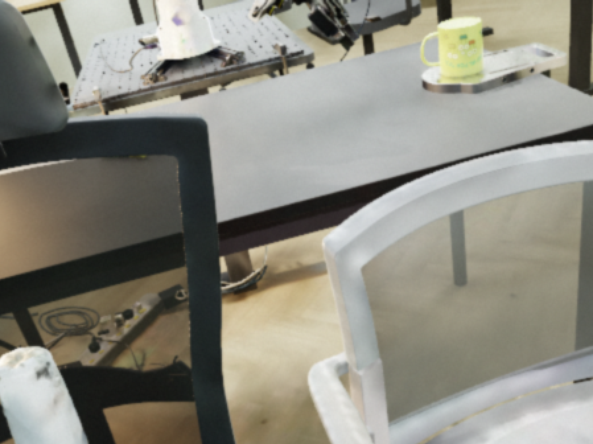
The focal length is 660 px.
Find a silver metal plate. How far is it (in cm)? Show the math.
Position in the image: (528, 62)
Edge pixels: (422, 86), (566, 54)
Span in the image = √((566 − 422)² + (86 − 54)²) = 148 px
Actual span ≈ 28.8 cm
Distance from the camera = focal length × actual span / span in the image = 660 × 28.8 / 148 = 128.4 cm
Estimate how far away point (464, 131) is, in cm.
112.5
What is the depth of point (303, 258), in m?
2.281
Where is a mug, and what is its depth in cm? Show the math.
Position in the image: (453, 37)
Edge pixels: (452, 18), (452, 76)
Span in the image = 76 − 18 = 58 px
Actual span ≈ 11.7 cm
Distance from the camera = focal length × actual span / span in the image = 660 × 11.7 / 58 = 133.1 cm
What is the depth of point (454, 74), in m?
1.308
